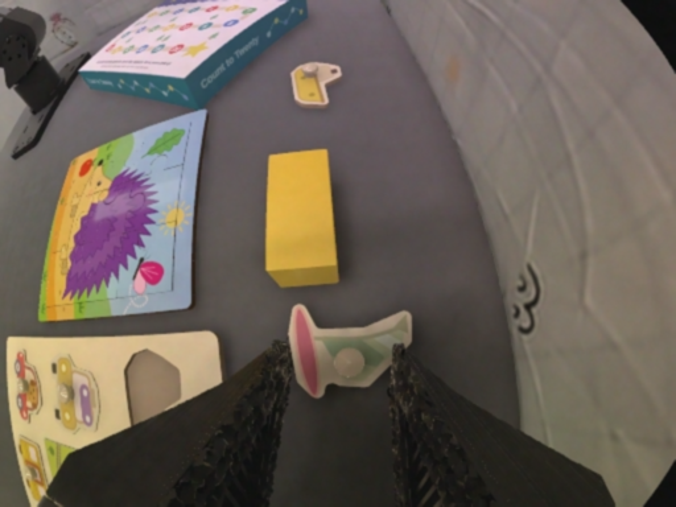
farther from camera (the yellow arch block @ [308, 189] vs the hedgehog puzzle board @ [196, 139]): the hedgehog puzzle board
the point at [317, 242] camera distance: 12 centimeters
viewer distance to the point at [330, 135]: 17 centimeters
Distance (the hedgehog puzzle board @ [196, 139], the yellow arch block @ [308, 189]): 10 centimeters
deeper of the point at [349, 205] and the point at [349, 407]: the point at [349, 205]
the point at [345, 412] behind the point at [267, 386] (depth): 5 centimeters
